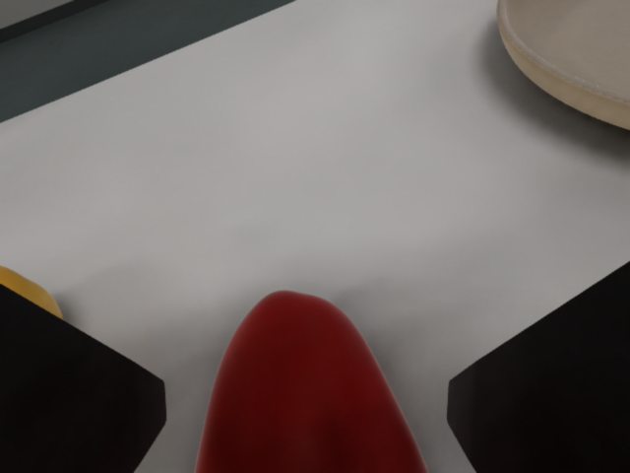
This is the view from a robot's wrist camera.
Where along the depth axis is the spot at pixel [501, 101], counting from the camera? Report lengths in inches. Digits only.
8.2
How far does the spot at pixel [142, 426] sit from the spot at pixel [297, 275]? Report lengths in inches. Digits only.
3.7
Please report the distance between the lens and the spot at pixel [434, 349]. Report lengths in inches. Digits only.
5.3
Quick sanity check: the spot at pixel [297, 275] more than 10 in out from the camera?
No.
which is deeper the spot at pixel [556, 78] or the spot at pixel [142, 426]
spot at pixel [556, 78]
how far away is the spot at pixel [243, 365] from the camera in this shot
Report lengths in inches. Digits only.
3.8
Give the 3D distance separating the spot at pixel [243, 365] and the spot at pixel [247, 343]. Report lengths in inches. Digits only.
0.3
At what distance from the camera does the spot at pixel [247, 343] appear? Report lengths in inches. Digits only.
4.0
